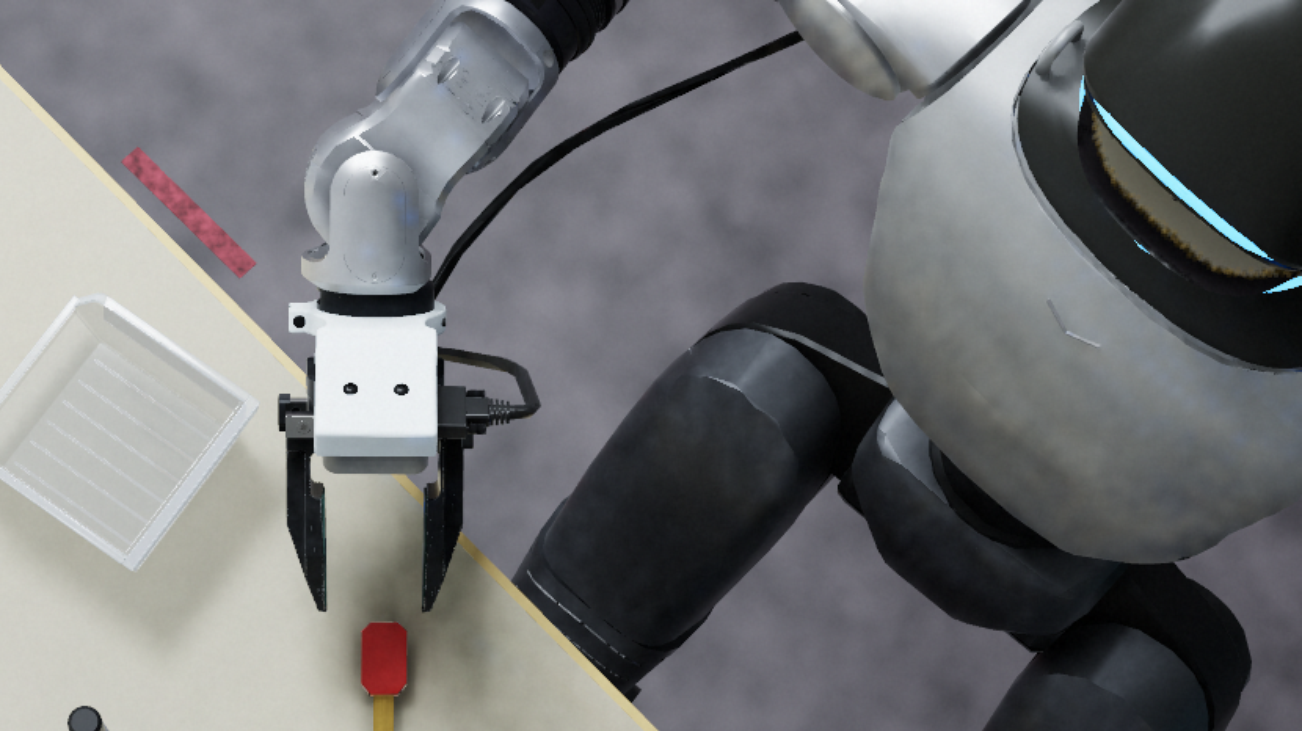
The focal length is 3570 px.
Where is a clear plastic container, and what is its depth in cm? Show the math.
Pixel: (138, 458)
Edges: (48, 512), (169, 338)
Size in the image = √((169 − 48)² + (512 − 338)²) = 212 px
Real size ≈ 9.3 cm
Distance = focal length × real size ÷ size in the image = 3570 × 9.3 ÷ 212 = 156.6 cm
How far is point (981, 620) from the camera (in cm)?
168.5
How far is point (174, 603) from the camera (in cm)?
157.5
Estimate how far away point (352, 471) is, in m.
1.412
